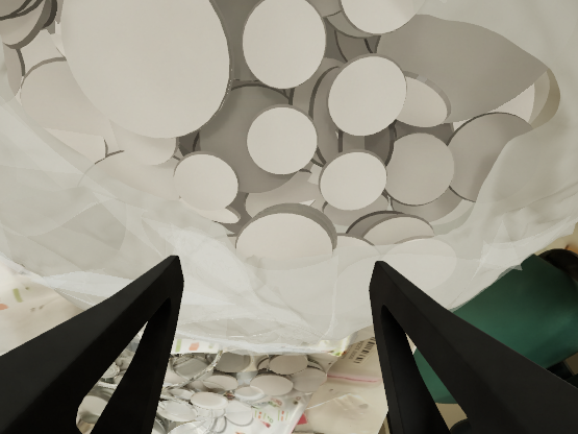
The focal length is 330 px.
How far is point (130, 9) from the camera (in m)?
0.110
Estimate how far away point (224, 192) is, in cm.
15.3
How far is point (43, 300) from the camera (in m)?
0.202
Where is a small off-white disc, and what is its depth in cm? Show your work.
Position in the image: (354, 95)
Edges: (340, 68), (392, 120)
Apparent size = √((392 - 340)² + (120 - 68)²) = 74 px
Physical size ≈ 2.9 cm
Distance from the camera = focal length × physical size / apparent size = 330 × 2.9 / 74 = 12.9 cm
